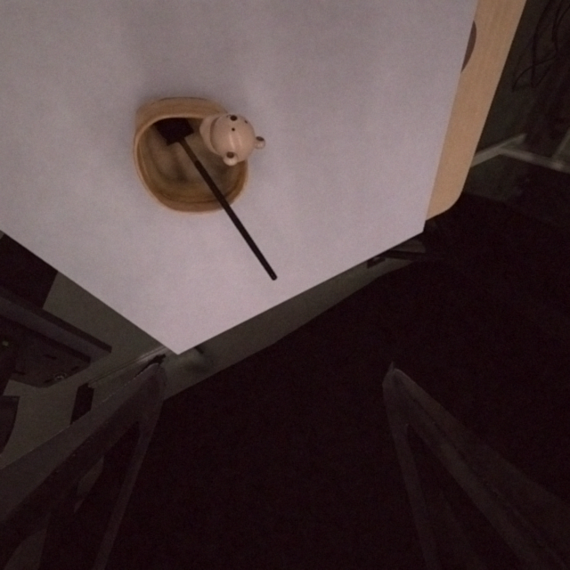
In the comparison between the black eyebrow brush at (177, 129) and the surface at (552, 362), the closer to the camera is the black eyebrow brush at (177, 129).
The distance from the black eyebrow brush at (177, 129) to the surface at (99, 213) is 11.6 centimeters.
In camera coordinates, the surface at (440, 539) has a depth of 7.2 centimeters.
